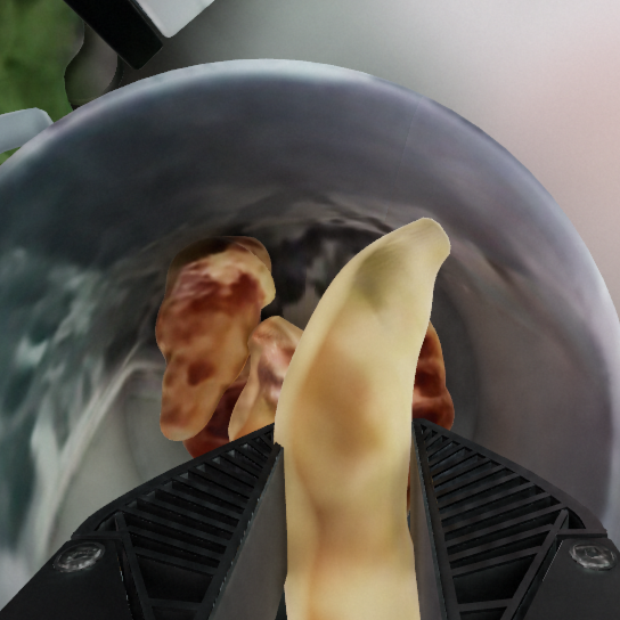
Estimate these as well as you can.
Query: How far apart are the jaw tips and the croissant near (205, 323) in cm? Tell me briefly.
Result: 11.7 centimeters.
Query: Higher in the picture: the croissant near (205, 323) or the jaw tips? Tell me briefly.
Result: The croissant near (205, 323) is higher in the picture.
